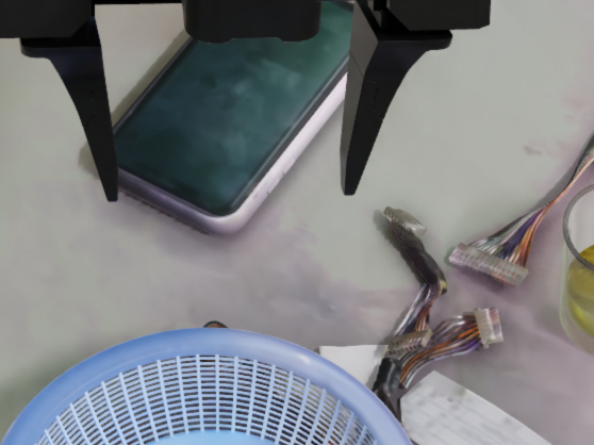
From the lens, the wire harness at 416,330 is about 1.29 metres away.
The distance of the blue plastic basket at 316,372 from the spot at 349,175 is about 0.17 metres.
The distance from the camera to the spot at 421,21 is 1.05 metres.
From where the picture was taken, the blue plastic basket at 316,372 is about 1.24 metres away.
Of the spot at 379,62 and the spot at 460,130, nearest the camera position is the spot at 379,62.
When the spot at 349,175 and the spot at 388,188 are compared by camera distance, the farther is the spot at 388,188.
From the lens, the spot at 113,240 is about 1.34 metres away.
